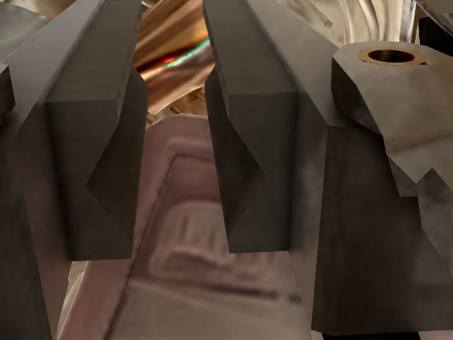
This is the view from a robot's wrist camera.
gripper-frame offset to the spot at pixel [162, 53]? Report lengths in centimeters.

0.3 left, 1.3 down, 4.5 forward

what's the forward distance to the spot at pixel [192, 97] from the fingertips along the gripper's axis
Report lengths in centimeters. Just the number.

8.9

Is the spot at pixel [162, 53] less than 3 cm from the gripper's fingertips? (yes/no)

No.

